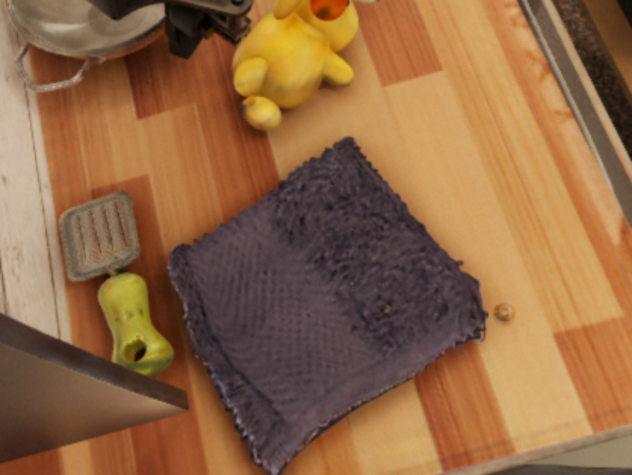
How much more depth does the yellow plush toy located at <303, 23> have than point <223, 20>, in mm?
About 46mm.
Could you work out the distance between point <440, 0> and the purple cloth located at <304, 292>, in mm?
About 164mm.
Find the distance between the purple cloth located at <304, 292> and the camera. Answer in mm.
About 320mm.
